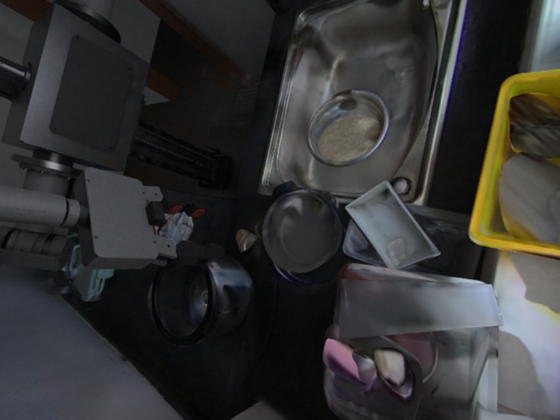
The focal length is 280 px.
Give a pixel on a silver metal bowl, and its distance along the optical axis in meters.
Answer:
[327, 111], 0.879 meters

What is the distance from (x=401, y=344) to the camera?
0.445m

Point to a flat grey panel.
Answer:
[437, 310]

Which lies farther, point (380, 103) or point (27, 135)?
point (380, 103)

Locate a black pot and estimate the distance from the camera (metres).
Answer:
(199, 293), 0.775 metres

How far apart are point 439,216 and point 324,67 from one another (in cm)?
62.9

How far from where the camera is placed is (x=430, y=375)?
16.24 inches

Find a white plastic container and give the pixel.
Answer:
(371, 219)

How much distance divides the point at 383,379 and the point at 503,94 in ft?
1.332

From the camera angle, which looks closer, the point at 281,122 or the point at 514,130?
the point at 514,130

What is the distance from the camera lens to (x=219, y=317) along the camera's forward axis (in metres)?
0.661

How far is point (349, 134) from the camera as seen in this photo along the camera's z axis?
2.832ft

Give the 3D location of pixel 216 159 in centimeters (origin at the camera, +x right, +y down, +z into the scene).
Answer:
(-32.0, -25.1, 137.9)

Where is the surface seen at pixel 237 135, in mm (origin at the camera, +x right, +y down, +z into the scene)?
(-224, -377, 1418)

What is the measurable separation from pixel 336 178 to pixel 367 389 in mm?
588

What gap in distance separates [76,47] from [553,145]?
87.9 centimetres

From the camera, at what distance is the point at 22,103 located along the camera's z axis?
0.583 m

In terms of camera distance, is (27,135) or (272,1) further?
(272,1)

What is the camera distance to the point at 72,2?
2.021 ft

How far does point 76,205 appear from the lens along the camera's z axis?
1.329 feet

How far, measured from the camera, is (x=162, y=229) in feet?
3.308
